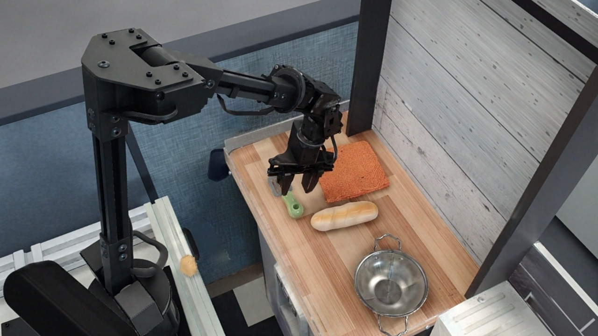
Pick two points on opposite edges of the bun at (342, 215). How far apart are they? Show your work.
Real size: about 10.1 cm
Endpoints: (311, 223), (377, 207)
Size in the image = sqrt((377 - 311)^2 + (223 - 207)^2) = 68 px
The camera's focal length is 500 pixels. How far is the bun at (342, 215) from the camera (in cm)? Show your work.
Distance = focal length * real size / size in the image = 500 * 10.1 / 68 = 74.3 cm
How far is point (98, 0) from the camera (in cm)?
206.3
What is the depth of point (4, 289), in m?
0.28
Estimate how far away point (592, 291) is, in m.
1.23
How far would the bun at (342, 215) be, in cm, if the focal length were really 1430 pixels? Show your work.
Distance = focal length * real size / size in the image = 1430 * 10.1 / 68 = 212.4 cm
